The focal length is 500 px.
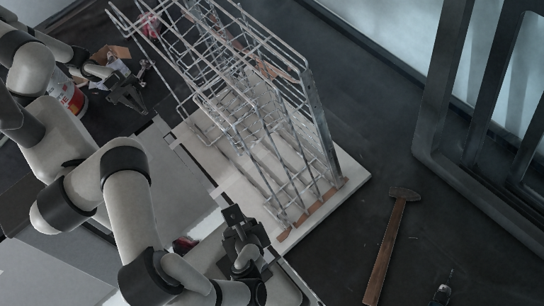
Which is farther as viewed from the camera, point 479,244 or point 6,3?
point 6,3

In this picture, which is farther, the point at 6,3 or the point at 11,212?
the point at 6,3

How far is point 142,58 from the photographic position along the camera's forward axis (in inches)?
68.14

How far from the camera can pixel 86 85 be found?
5.679 ft

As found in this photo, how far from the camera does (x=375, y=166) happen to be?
1.31m

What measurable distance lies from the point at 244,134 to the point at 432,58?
0.59m

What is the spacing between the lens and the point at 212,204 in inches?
87.21

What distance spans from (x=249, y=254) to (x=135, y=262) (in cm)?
35.5

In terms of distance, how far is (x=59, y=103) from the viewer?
3.439 ft

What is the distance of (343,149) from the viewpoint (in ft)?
4.38

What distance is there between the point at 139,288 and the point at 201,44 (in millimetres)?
1105

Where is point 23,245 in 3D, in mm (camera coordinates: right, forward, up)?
(-823, 1668, -306)

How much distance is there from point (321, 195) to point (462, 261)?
365mm

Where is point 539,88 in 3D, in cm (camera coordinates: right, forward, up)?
(54.6, 102.8, 13.1)

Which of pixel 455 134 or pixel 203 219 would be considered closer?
pixel 455 134

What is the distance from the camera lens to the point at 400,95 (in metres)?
1.39

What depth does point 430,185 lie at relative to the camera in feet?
4.08
